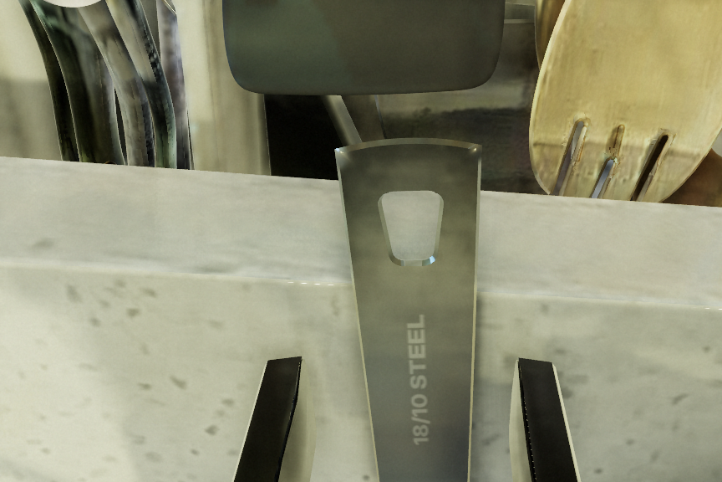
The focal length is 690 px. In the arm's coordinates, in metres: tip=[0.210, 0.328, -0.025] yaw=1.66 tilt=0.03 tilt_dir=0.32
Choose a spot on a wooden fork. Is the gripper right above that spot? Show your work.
Wooden fork: at (695, 78)
Where the gripper would land: (411, 367)
Error right in the image ≈ 0.082 m
Error up in the image ≈ 0.021 m
Image right, in the arm's axes = (cos(yaw), sin(yaw)) = (cos(1.66), sin(1.66)) = (-0.089, 0.996)
Image up, in the arm's axes = (-sin(yaw), cos(yaw)) = (-0.996, -0.089)
Move = error right × image right + error up × image up = 0.082 × (-0.089, 0.996) + 0.021 × (-0.996, -0.089) = (-0.028, 0.080) m
Goal = tip + move = (0.210, 0.328) + (-0.028, 0.080) = (0.182, 0.408) m
Length of the move = √((-0.028)² + 0.080²) = 0.085 m
Lined up (within 0.02 m)? 0.085 ≥ 0.02, so no
